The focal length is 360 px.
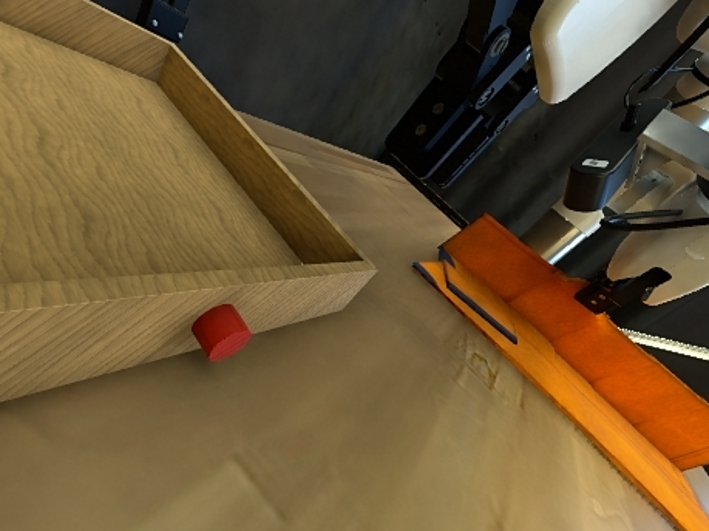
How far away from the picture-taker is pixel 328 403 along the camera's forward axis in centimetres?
16.9

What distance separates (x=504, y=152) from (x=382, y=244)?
0.91m

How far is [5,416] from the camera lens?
89 millimetres

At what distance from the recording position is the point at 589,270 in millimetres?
1130

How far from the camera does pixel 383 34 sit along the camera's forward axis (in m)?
0.83

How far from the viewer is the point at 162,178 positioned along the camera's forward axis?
0.701 feet

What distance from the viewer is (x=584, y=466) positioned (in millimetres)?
303

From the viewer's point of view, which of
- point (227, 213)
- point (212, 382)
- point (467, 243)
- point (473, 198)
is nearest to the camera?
point (212, 382)

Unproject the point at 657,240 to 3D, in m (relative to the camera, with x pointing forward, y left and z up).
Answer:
(0.313, -0.244, 0.019)

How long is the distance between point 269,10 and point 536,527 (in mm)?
706

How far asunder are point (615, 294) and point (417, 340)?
0.689 ft

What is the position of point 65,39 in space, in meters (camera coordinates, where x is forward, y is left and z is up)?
(0.258, 0.212, 0.164)

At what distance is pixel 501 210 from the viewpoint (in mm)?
1168

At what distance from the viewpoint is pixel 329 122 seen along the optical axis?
924 millimetres

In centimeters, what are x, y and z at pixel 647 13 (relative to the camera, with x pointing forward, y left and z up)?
(17.2, -12.6, 10.9)

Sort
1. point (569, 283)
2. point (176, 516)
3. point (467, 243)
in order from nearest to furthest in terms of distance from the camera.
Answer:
1. point (176, 516)
2. point (569, 283)
3. point (467, 243)

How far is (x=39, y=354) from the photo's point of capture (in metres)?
0.09

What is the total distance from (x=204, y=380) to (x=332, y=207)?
0.28 meters

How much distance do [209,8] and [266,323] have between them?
542 mm

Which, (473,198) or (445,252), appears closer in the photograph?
(445,252)

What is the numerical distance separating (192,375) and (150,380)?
15 mm

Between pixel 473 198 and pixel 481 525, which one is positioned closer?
pixel 481 525

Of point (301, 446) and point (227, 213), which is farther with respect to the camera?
point (227, 213)
